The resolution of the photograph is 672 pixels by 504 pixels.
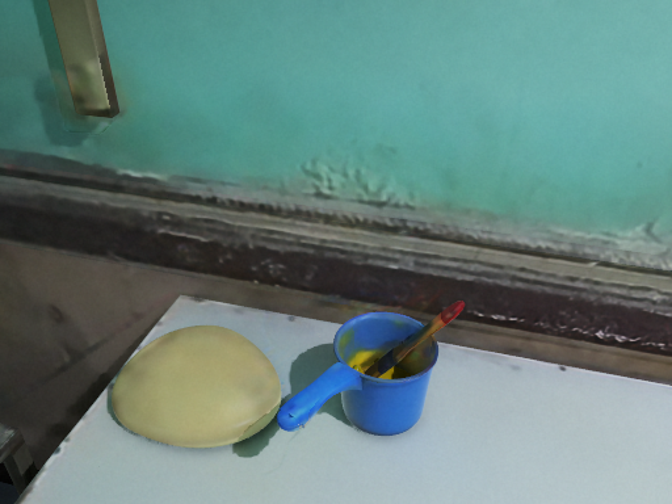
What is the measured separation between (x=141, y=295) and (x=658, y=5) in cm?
99.2

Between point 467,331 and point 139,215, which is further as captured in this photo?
point 139,215

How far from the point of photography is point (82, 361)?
143.0 cm

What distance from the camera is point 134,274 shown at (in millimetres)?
1229

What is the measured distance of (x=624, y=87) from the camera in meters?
0.793

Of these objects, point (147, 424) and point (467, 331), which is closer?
point (147, 424)

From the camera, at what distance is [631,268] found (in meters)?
0.919

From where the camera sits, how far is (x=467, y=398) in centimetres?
96.4

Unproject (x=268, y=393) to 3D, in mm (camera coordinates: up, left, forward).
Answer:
(-207, 99, 931)

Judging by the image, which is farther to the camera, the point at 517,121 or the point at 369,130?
the point at 369,130

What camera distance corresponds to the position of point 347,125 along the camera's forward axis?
929 mm

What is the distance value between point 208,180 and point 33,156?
1.129ft

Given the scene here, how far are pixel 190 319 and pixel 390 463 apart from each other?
45.3cm

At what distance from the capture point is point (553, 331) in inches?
39.99

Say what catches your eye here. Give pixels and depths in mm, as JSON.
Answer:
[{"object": "blue cup", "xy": [393, 391], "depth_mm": 841}]

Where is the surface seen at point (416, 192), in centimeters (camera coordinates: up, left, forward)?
(9.0, -12.1, 95.6)

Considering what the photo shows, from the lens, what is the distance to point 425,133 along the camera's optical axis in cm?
90.1

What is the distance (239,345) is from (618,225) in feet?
1.941
